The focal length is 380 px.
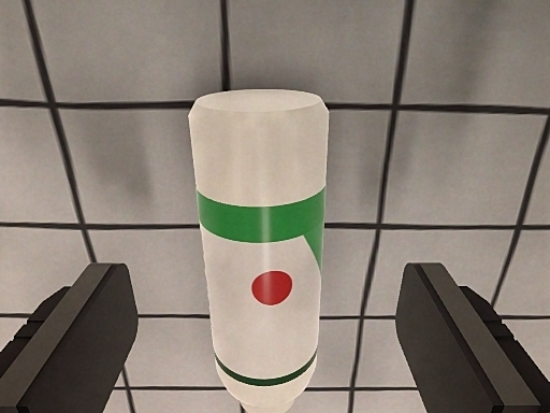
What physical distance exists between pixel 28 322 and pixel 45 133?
59 millimetres

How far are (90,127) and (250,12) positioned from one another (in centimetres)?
5.5

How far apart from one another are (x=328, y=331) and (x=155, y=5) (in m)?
0.119

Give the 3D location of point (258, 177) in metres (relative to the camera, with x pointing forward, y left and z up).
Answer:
(0.079, 0.003, 0.006)

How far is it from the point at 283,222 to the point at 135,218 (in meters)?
0.058

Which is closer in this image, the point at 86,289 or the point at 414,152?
the point at 86,289

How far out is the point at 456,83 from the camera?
0.103m

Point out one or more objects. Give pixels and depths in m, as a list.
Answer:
- white bottle [241, 232]: 0.085 m

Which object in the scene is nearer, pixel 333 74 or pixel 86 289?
pixel 86 289

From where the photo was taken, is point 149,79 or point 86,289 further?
point 149,79

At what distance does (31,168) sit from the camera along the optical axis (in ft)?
0.369

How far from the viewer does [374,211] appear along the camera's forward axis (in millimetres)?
120

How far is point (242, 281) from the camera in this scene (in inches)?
3.59

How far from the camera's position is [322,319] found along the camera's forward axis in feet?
0.457

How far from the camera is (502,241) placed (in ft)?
0.412

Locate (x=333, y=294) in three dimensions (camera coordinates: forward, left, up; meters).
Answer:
(0.134, -0.021, -0.031)

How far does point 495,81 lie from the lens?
10.3 cm

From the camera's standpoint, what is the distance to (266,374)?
0.104m
